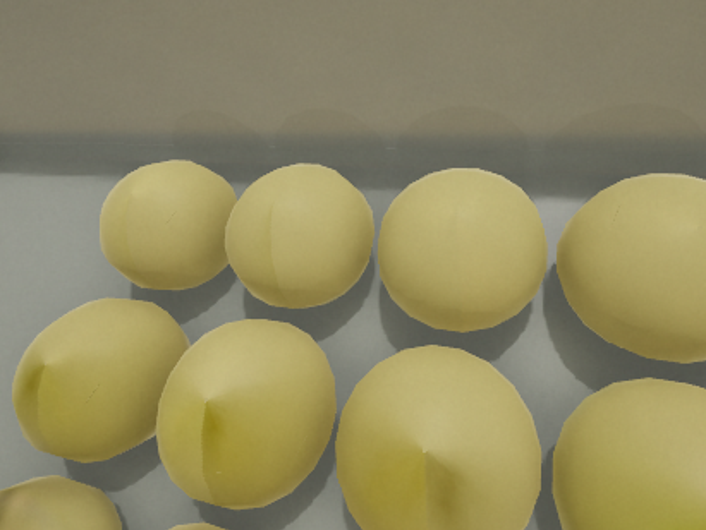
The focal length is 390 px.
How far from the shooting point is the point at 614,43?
0.069 m

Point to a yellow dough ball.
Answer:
[650, 285]

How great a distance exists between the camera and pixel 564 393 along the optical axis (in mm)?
73

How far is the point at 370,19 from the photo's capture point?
8.0cm

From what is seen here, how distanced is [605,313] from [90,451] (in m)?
0.098

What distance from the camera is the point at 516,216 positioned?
0.216ft

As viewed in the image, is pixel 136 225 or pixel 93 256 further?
pixel 93 256

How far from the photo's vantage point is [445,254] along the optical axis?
0.066 meters

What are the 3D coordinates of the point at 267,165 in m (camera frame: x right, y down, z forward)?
(-0.025, -0.030, 0.117)

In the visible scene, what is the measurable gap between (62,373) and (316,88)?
0.080m

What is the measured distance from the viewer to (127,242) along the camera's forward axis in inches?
3.51

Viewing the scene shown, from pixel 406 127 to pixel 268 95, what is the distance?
3.7 cm

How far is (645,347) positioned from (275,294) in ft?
0.221

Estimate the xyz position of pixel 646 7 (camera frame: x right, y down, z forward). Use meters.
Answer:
(0.052, -0.046, 0.064)

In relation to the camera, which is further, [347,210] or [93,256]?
[93,256]

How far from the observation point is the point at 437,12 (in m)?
0.075

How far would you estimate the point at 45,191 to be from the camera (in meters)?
0.140
